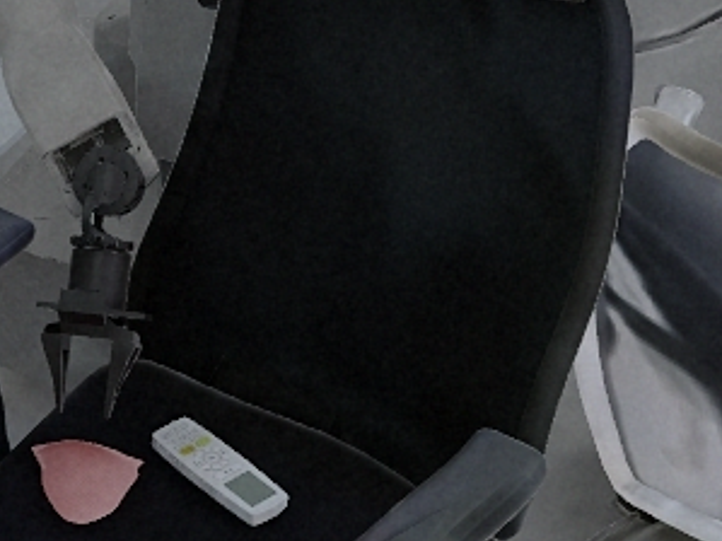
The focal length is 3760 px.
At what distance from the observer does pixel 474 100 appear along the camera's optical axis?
3.54 m

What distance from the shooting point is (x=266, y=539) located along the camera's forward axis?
11.652 feet

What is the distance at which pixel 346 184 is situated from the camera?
3625 millimetres

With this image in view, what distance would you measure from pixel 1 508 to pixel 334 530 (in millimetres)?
318

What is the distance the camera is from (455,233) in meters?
3.56

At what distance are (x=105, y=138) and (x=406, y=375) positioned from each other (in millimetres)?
367

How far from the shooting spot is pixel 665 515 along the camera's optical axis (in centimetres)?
376.7

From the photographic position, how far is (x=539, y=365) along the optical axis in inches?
138.00

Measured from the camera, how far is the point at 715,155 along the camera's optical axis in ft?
11.52

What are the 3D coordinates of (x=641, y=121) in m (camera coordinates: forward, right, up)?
(3.550, 0.264, 0.140)

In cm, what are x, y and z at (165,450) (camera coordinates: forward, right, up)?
(360.2, -18.7, -17.3)

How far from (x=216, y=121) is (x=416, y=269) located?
250mm

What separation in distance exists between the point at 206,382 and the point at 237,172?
0.867ft

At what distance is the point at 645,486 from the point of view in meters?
3.79

